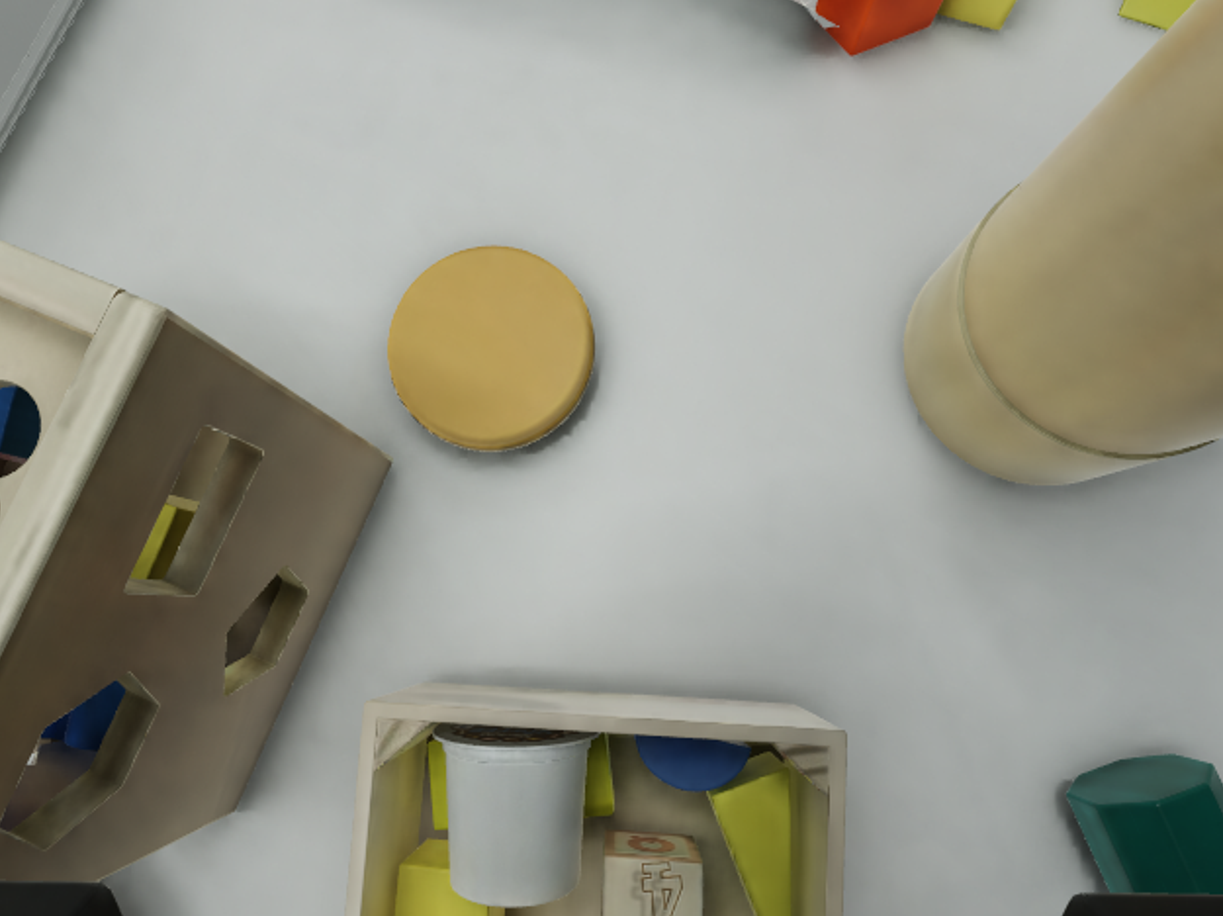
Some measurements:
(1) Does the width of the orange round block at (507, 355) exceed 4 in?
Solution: No.
